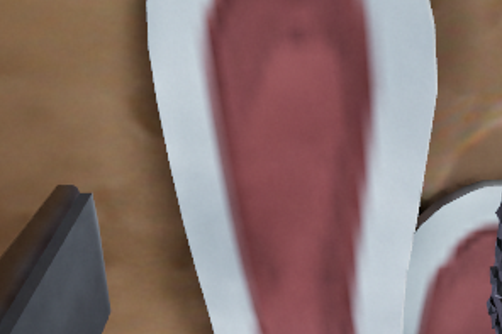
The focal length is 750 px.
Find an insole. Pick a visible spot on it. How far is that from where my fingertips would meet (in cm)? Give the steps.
Where the fingertips would meet: at (298, 251), depth ≈ 12.7 cm
Insole: at (250, 80), depth ≈ 14.6 cm
Ahead = object depth - fingertip depth = 14.6 - 12.7 = 1.9 cm
Right of the fingertips ≈ -1.0 cm
Down from the fingertips ≈ -3.0 cm
Total distance = √(ahead² + right² + down²) = √(1.9² + (-1.0)² + (-3.0)²) = 3.7 cm
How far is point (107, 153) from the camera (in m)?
0.16
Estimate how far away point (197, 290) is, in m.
0.19
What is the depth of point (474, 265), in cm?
19.3
